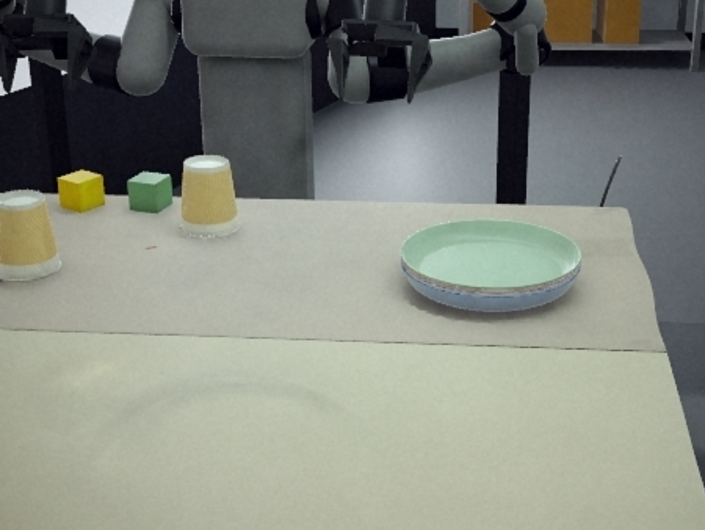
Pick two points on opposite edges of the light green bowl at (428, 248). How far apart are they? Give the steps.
True size ~ 19.0 cm
Edge pixels: (401, 254), (581, 254)
Size in pixels = 581 - 401 = 180 px
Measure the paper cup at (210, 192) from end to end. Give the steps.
True size ~ 9.9 cm
Edge pixels: (210, 155), (210, 237)
Size in pixels = 237 - 155 = 82 px
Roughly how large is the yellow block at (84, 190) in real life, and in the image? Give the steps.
True size ~ 5.2 cm
Edge pixels: (59, 193), (103, 189)
Size in pixels = sqrt((103 - 59)**2 + (193 - 189)**2) = 44 px
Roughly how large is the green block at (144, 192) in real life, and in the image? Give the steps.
True size ~ 5.3 cm
Edge pixels: (128, 192), (171, 192)
Size in pixels = 171 - 128 = 43 px
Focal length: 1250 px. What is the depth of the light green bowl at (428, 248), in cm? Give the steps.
Distance = focal length * true size / size in pixels = 1250 * 19.0 / 180 = 131.9 cm
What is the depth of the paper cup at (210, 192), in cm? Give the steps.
Distance = focal length * true size / size in pixels = 1250 * 9.9 / 82 = 150.9 cm
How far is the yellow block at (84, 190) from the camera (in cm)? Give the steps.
Distance = focal length * true size / size in pixels = 1250 * 5.2 / 44 = 147.7 cm
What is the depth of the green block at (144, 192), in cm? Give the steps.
Distance = focal length * true size / size in pixels = 1250 * 5.3 / 43 = 154.1 cm
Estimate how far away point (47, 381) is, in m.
1.113
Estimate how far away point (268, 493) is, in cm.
94.7
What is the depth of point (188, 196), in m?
1.429
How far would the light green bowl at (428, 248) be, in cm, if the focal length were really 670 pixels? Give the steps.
Distance = focal length * true size / size in pixels = 670 * 19.0 / 180 = 70.7 cm
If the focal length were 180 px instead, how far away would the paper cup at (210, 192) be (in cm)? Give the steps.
Distance = focal length * true size / size in pixels = 180 * 9.9 / 82 = 21.7 cm
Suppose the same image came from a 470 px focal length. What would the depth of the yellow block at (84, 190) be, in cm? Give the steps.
Distance = focal length * true size / size in pixels = 470 * 5.2 / 44 = 55.5 cm
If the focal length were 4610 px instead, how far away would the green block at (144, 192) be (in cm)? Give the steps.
Distance = focal length * true size / size in pixels = 4610 * 5.3 / 43 = 568.2 cm
